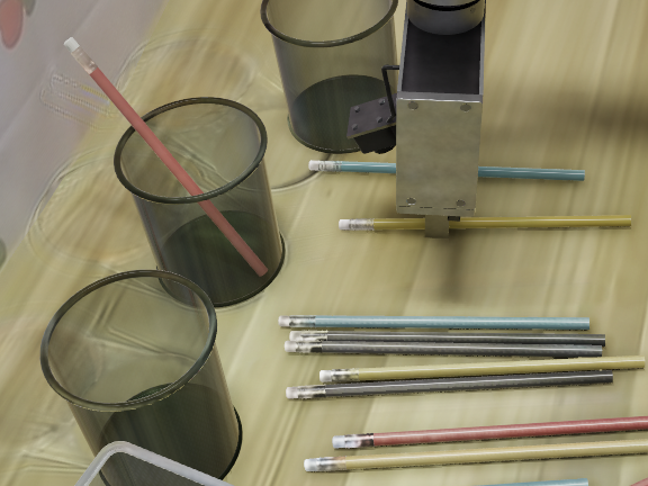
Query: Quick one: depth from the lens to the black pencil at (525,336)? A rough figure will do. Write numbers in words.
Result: seventy-one centimetres
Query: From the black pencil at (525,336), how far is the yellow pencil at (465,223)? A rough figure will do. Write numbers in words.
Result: ten centimetres
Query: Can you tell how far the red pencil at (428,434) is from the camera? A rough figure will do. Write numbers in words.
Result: sixty-seven centimetres
